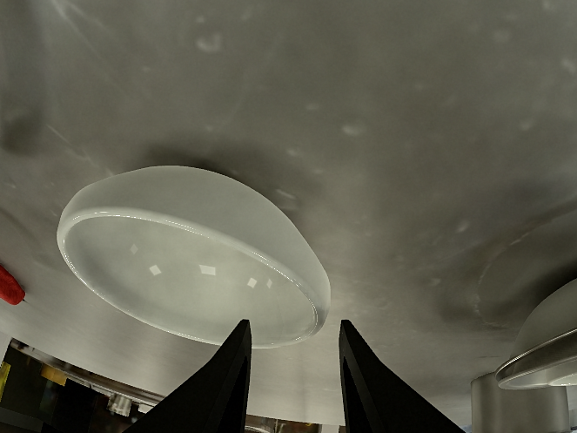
what depth is the spot at pixel 503,11 at
Report lengths in inches. 2.8 inches
From where the camera sits, does the white bowl at 252,261 lie nearer than the spot at pixel 25,43? Reply YES or NO. NO
Depth of the spot at pixel 355,165 from the viewer? Report lengths in inches. 5.1 inches
Report the depth value at the spot at pixel 558,57. Report lengths in inches. 3.0 inches
the camera and the spot at pixel 105,68 more than 2 inches apart? Reply YES or NO. YES
In terms of distance to the camera, which is greater: the spot at pixel 340,17 or the spot at pixel 62,113? the spot at pixel 62,113
